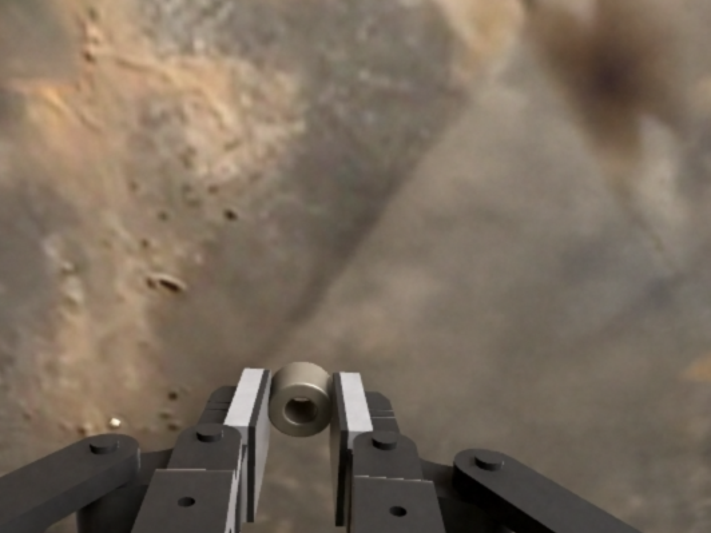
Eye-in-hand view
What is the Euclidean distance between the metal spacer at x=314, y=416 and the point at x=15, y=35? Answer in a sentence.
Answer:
Taking depth into account, the metal spacer at x=314, y=416 and the point at x=15, y=35 are 4.9 in apart.
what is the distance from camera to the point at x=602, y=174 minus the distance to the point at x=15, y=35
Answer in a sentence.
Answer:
Along the depth axis, the point at x=602, y=174 lies beyond the point at x=15, y=35 by 0.9 in.
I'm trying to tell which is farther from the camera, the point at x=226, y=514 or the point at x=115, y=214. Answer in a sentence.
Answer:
Checking the point at x=226, y=514 against the point at x=115, y=214, the farther from the camera turns out to be the point at x=115, y=214.
